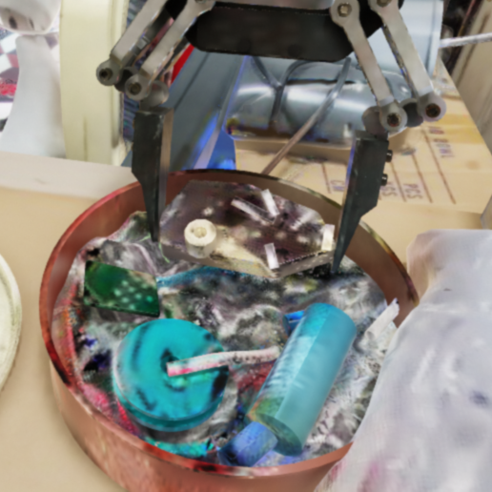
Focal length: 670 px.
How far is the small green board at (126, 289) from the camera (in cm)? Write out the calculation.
Physical size ≈ 3.1 cm
Edge pixels: (83, 282), (158, 295)
Size in pixels = √((158 − 83)² + (295 − 282)²) = 76 px
Distance from the camera = focal length × physical size ÷ size in pixels = 670 × 3.1 ÷ 76 = 27.3 cm
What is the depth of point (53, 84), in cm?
116.6
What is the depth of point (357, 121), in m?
0.58
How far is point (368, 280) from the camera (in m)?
0.30
